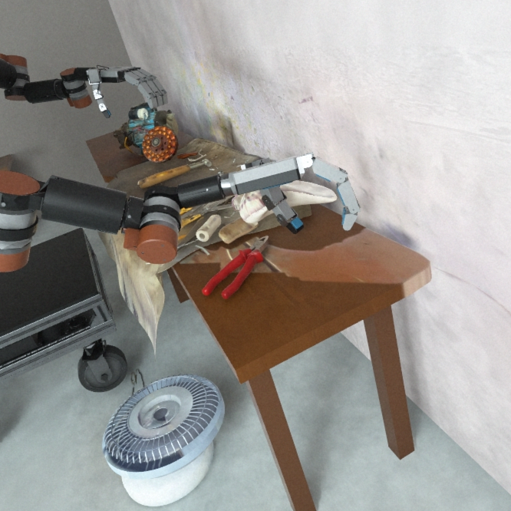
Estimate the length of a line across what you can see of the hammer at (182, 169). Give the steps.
Real size ≈ 23.1 cm
Edge pixels: (138, 184), (209, 161)
Size in the image = sqrt((209 - 138)^2 + (184 - 161)^2) = 75 px
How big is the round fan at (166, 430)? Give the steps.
Real size ≈ 27.1 cm
Edge pixels: (138, 390), (201, 481)
Size in the image = sqrt((201 - 138)^2 + (481 - 390)^2) = 111 px
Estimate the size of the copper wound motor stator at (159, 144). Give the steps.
Real size ≈ 13.1 cm
Edge pixels: (146, 158), (173, 131)
Size in the image = sqrt((173 - 146)^2 + (158 - 131)^2) = 38 px
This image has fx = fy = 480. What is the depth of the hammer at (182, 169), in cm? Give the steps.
Depth = focal length * real size / size in the image = 480 * 23.1 / 75 = 147.8 cm
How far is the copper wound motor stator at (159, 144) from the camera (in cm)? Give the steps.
Depth = focal length * real size / size in the image = 480 * 13.1 / 38 = 165.5 cm
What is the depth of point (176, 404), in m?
1.14
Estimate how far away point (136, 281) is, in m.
1.17
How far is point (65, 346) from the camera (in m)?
1.27
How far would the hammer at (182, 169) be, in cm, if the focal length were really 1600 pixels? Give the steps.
Depth = focal length * real size / size in the image = 1600 * 23.1 / 75 = 492.8 cm
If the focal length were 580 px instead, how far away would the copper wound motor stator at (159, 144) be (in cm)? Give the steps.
Depth = focal length * real size / size in the image = 580 * 13.1 / 38 = 199.9 cm
